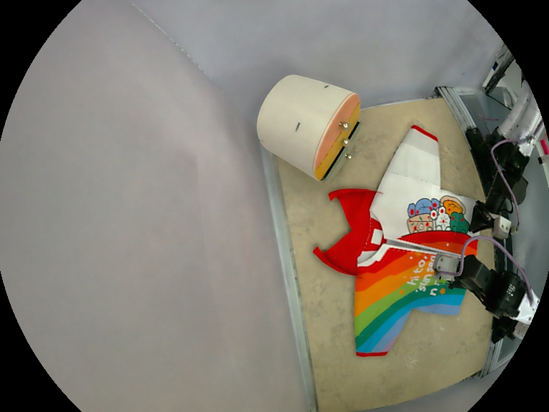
the spot at (306,356)–the spot at (114,294) distance (cm): 63.5
the cream cylinder at pixel (322,131)–the spot at (239,380) distance (cm): 47.6
the spot at (313,12)–the spot at (282,69) distance (cm): 18.5
the spot at (203,248)–the spot at (221,13) distance (cm): 44.9
